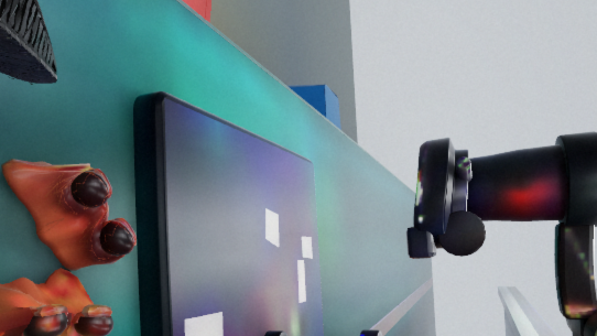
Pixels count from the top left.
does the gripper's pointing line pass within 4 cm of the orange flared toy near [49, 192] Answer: No
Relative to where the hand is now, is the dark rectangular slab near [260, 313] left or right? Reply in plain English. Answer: From the hand's current position, the dark rectangular slab near [260, 313] is to the right.
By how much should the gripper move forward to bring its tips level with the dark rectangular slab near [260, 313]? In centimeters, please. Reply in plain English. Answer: Looking down the gripper's axis, the fingertips are behind the dark rectangular slab near [260, 313] by 32.5 cm.
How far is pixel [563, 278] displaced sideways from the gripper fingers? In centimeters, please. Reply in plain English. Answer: Compared with the fingertips, pixel [563, 278] sits off to the side by 27.7 cm right.
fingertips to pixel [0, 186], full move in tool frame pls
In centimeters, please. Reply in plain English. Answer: Using the gripper's own axes, the move from the fingertips to pixel [0, 186] is 6.7 cm left, 1.8 cm up and 6.3 cm forward.
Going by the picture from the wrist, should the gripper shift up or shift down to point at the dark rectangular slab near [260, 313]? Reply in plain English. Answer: For the jaws to point directly at the dark rectangular slab near [260, 313], the camera frame direction is down.
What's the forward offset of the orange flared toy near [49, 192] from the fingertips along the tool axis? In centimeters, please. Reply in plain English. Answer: The gripper's remaining advance to be level with the orange flared toy near [49, 192] is 7.5 cm.
